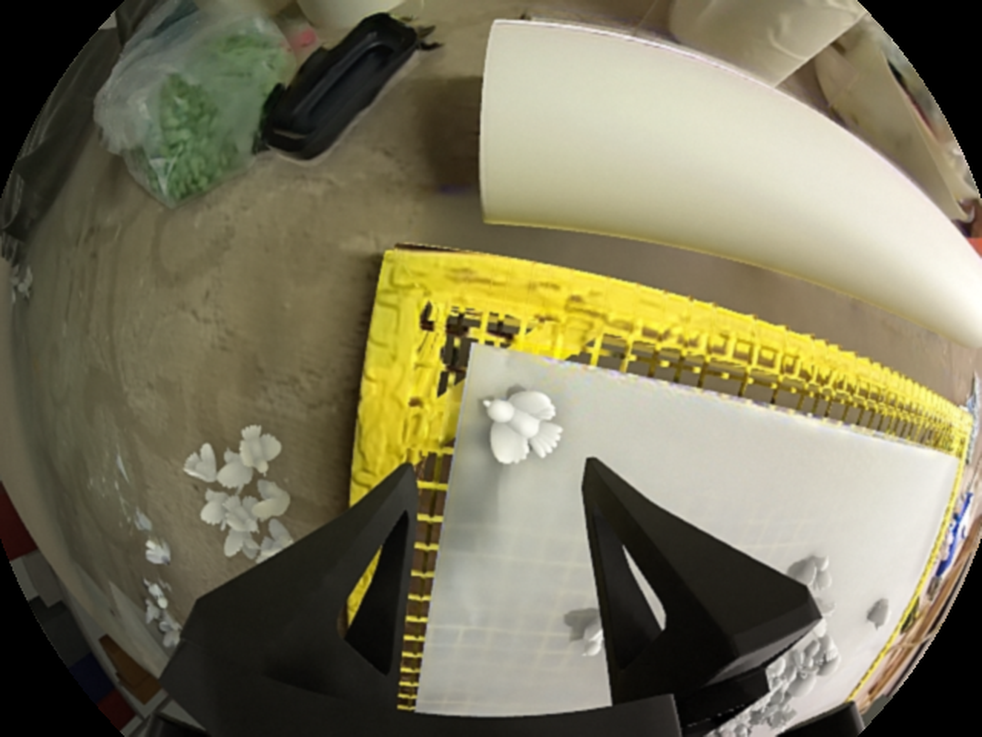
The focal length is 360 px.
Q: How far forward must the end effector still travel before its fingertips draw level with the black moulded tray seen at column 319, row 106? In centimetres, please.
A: 16.8 centimetres in the pointing direction.
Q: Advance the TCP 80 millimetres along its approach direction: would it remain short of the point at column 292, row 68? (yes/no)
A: Yes
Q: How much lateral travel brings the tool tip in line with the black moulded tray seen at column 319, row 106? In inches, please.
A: 4.9 inches left, more or less.
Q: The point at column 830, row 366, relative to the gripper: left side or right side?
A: The answer is right.
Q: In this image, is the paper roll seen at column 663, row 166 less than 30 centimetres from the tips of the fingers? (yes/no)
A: Yes
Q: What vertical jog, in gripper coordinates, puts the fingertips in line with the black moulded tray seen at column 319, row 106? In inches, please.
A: Move the gripper 6.2 inches up.
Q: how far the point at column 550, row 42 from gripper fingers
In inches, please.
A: roughly 5.8 inches
